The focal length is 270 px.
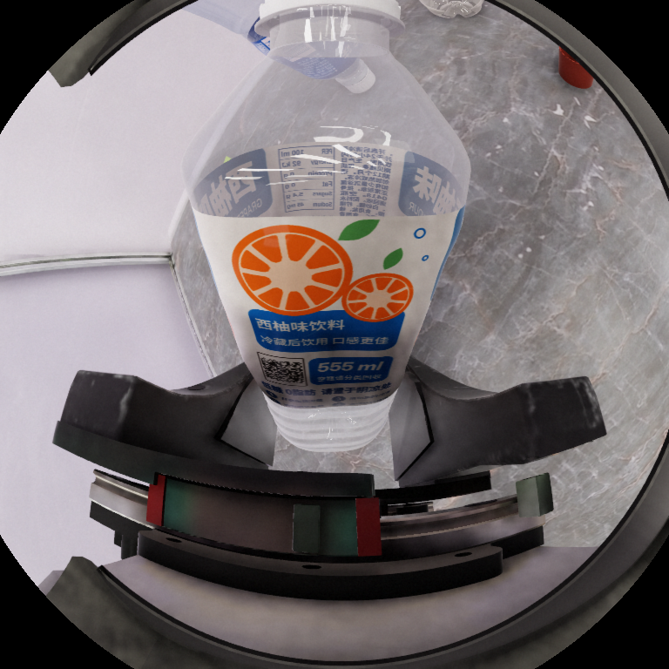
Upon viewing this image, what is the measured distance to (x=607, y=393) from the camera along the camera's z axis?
0.111 metres

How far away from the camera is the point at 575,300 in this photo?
0.401 ft

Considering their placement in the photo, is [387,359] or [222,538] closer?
[222,538]

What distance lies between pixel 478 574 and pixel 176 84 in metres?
0.508

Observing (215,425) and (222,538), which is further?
(215,425)

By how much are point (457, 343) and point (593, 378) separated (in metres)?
0.106

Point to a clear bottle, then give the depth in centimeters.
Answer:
[339, 307], 5.4 centimeters

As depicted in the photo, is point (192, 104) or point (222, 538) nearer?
point (222, 538)

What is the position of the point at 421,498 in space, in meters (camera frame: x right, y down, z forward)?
(0.026, 0.048, 0.066)

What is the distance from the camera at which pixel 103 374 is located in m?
0.037

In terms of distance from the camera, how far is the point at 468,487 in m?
0.067

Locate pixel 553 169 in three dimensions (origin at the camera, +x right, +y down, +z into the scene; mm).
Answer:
(147, -110, 113)

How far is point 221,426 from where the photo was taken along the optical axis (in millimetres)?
70

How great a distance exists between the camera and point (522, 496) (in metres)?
0.027

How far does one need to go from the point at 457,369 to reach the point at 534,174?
5.95 inches

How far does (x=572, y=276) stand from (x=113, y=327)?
58.7 centimetres

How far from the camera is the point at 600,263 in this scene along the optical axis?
107 mm

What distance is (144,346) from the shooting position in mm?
387
